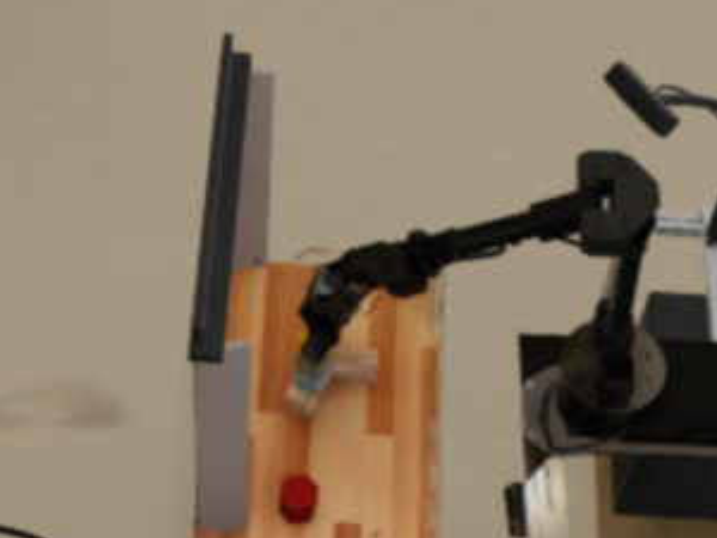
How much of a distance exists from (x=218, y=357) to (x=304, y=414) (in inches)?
15.56

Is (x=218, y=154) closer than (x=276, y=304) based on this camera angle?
Yes

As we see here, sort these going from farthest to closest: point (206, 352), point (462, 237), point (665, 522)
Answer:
1. point (665, 522)
2. point (462, 237)
3. point (206, 352)

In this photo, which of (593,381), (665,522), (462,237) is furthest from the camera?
(665,522)

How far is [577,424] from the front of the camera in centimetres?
195.0

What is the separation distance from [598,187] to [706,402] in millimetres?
374

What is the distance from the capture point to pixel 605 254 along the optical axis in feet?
5.399

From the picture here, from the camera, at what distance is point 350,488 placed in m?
1.957

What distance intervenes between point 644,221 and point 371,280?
0.943 ft

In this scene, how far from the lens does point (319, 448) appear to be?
6.503 feet

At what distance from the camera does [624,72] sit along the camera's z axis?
177.4cm

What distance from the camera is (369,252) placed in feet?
5.785

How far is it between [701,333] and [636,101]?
19.56 inches

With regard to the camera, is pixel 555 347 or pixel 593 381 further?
pixel 555 347

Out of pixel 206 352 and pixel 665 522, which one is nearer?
pixel 206 352

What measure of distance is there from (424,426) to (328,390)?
0.115 meters

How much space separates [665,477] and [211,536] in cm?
64.8

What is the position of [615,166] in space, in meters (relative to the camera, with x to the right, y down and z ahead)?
(0.240, -0.096, 1.667)

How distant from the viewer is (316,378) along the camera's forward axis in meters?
1.958

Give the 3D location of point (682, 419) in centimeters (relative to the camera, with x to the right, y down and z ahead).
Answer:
(34.6, 16.1, 191.8)

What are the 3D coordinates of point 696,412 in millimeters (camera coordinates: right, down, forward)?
(363, 154, 1923)

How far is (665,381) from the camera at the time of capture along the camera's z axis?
1.942 m

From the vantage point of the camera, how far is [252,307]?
207.9cm
